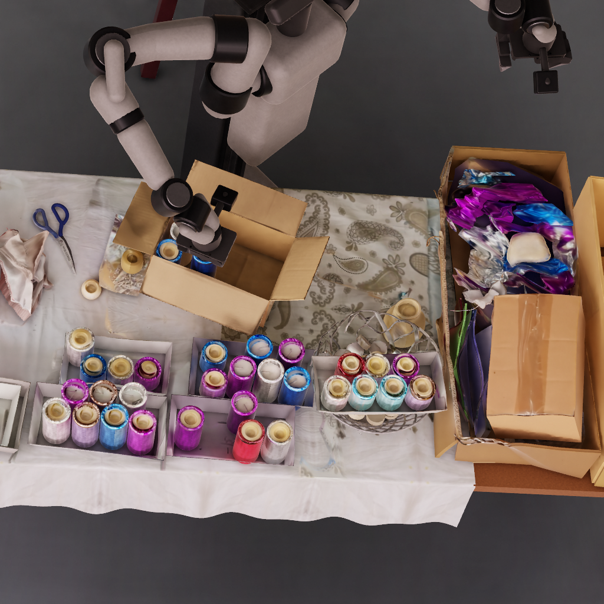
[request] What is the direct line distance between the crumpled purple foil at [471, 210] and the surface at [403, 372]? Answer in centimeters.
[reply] Approx. 42 cm
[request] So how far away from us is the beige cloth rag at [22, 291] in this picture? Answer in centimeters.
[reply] Approx. 352 cm
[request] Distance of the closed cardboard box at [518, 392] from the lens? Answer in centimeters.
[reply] Approx. 340 cm
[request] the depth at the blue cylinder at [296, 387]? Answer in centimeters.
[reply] Approx. 345 cm
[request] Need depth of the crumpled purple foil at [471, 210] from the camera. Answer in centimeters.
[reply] Approx. 366 cm
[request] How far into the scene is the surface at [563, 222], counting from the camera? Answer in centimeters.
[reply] Approx. 367 cm
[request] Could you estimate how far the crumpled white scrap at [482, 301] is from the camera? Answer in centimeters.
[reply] Approx. 355 cm
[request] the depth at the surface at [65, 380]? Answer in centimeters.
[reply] Approx. 350 cm
